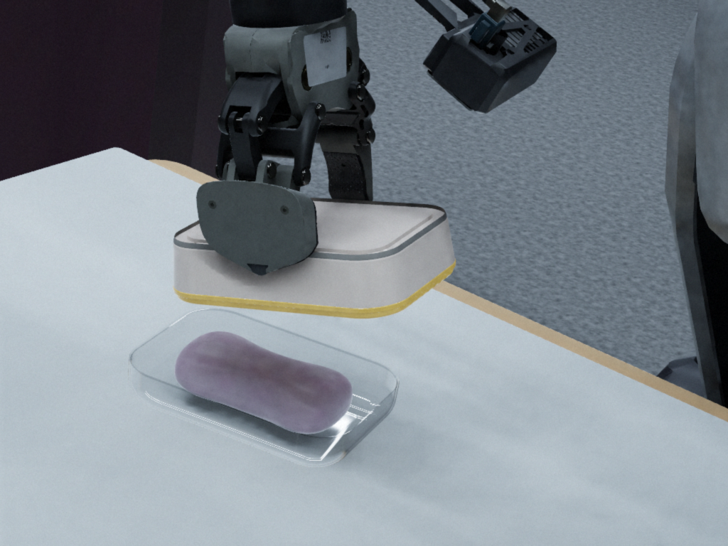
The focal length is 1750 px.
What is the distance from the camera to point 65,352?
979mm

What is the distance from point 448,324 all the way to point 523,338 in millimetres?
46

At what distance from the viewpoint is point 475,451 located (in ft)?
3.10

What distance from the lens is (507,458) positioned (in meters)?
0.94

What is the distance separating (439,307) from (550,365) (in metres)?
0.09

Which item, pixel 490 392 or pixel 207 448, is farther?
pixel 490 392

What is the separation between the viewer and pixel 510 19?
0.84 m

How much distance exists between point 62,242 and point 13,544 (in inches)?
12.91

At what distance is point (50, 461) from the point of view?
34.56 inches

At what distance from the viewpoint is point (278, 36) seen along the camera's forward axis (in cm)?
82.3

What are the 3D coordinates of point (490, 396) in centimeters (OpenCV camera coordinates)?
(7.2, 7.1, 100.3)

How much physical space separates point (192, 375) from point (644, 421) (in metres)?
0.26

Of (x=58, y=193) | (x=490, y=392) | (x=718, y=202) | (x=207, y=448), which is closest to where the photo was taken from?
(x=207, y=448)

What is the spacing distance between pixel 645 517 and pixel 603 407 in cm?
11.2

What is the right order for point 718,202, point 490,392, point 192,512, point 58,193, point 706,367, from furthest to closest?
point 706,367, point 58,193, point 718,202, point 490,392, point 192,512

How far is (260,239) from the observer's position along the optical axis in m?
0.84

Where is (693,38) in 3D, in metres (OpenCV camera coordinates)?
(0.213, -0.151, 1.133)

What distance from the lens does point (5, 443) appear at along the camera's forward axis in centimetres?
88.6

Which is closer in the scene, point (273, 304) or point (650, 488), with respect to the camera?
point (273, 304)

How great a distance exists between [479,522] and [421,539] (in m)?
0.04

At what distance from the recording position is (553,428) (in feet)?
3.22

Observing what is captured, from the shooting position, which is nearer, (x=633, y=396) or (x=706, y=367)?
(x=633, y=396)

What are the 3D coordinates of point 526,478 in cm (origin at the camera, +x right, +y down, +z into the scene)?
(8.6, 10.8, 92.8)
